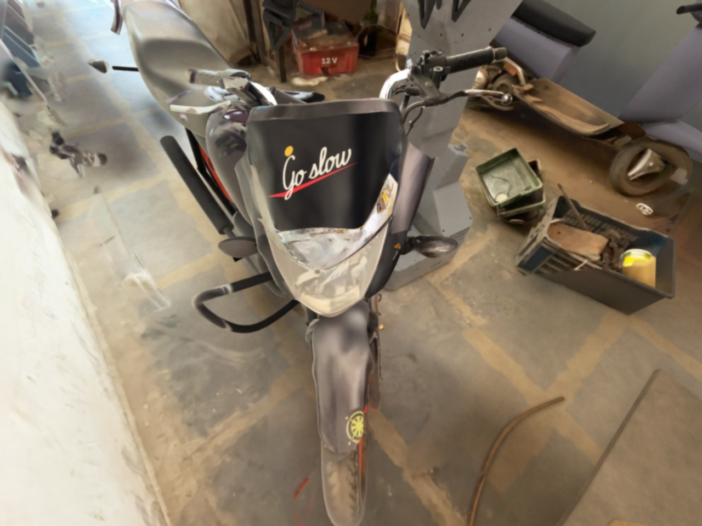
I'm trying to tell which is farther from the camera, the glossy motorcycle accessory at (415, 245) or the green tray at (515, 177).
the green tray
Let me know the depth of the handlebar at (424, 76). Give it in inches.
about 25.2 inches
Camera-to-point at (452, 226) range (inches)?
about 59.2 inches
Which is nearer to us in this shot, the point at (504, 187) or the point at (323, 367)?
the point at (323, 367)
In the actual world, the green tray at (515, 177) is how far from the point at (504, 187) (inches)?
about 5.1 inches
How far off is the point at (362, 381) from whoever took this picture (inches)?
about 29.6 inches
